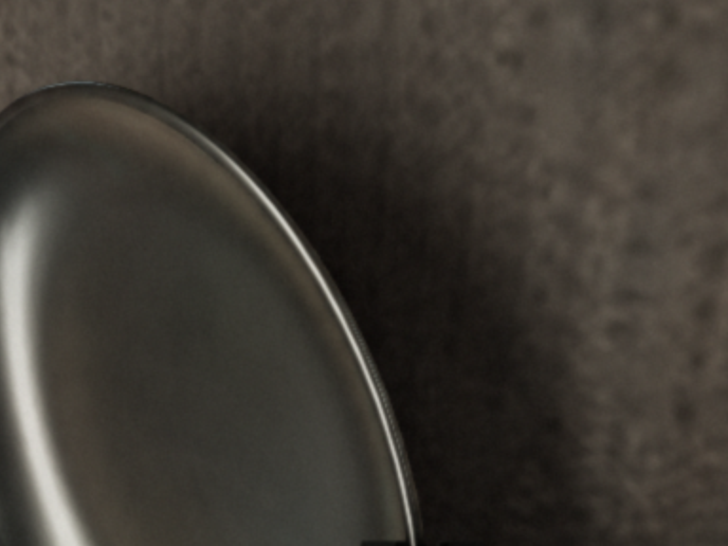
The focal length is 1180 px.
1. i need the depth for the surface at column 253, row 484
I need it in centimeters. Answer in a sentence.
The surface at column 253, row 484 has a depth from the camera of 21.3 cm.
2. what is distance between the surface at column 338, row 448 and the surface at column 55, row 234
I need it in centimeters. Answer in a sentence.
Measured point to point, the surface at column 338, row 448 and the surface at column 55, row 234 are 8.1 cm apart.
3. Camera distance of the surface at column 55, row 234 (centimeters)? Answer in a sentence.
Looking through the camera, the surface at column 55, row 234 is about 23.8 cm away.
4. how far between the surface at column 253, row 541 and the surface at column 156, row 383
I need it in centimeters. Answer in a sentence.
The direct distance between the surface at column 253, row 541 and the surface at column 156, row 383 works out to 3.5 cm.
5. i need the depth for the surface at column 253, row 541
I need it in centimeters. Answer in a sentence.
The distance from the camera to the surface at column 253, row 541 comes out to 21.7 cm.
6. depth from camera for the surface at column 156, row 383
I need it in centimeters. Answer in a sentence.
The surface at column 156, row 383 has a depth from the camera of 22.7 cm.
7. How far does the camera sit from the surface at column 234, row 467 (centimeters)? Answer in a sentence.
The surface at column 234, row 467 sits 21.6 cm from the camera.
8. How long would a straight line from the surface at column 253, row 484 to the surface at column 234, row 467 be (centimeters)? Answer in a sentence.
The 3D distance between the surface at column 253, row 484 and the surface at column 234, row 467 comes to 0.5 cm.
